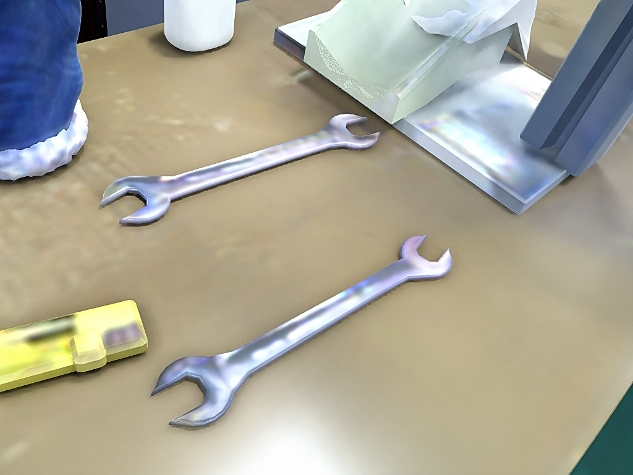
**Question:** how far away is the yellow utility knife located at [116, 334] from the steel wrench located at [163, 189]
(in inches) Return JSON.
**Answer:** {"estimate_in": 3.7}

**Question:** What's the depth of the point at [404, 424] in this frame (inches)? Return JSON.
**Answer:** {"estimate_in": 10.0}

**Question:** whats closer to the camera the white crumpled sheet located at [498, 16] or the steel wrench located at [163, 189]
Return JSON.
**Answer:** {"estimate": "steel wrench"}

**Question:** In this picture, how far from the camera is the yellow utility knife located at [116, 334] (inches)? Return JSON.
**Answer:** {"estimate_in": 9.8}

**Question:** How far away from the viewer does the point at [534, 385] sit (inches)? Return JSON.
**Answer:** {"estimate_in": 11.0}

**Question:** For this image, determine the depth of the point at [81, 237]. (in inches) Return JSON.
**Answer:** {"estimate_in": 11.5}

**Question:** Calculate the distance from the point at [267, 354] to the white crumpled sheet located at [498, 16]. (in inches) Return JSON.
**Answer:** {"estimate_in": 11.1}

